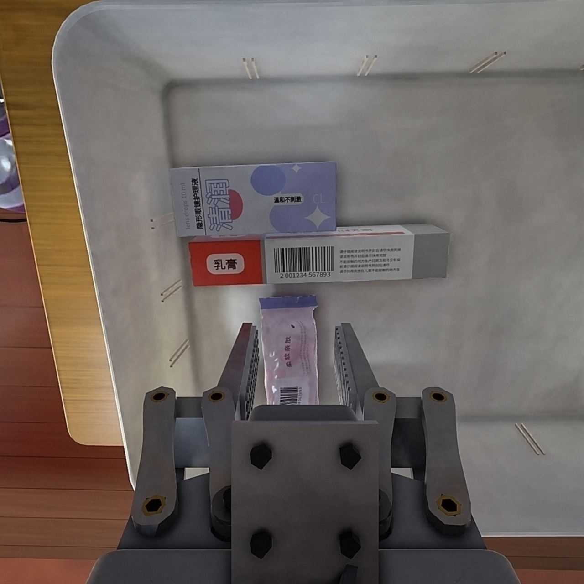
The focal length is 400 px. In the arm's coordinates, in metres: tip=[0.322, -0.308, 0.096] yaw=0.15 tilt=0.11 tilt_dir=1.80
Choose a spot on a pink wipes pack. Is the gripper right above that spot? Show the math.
Pink wipes pack: pixel (299, 346)
Going straight down, the gripper lands at: (296, 317)
Offset right in the image ≈ 0.002 m
Offset up in the image ≈ -0.016 m
Image right, in the arm's axes = (cos(yaw), sin(yaw)) = (cos(0.15), sin(0.15)) = (0.989, 0.149)
Image up, in the arm's axes = (-sin(yaw), cos(yaw)) = (-0.149, 0.989)
Move = offset right × image right + offset up × image up = 0.002 × (0.989, 0.149) + (-0.016) × (-0.149, 0.989) = (0.004, -0.016) m
New position = tip + move = (0.322, -0.308) + (0.004, -0.016) = (0.326, -0.324) m
Length of the move = √(0.004² + (-0.016)²) = 0.016 m
Lined up (within 0.02 m)? 0.016 < 0.02, so yes
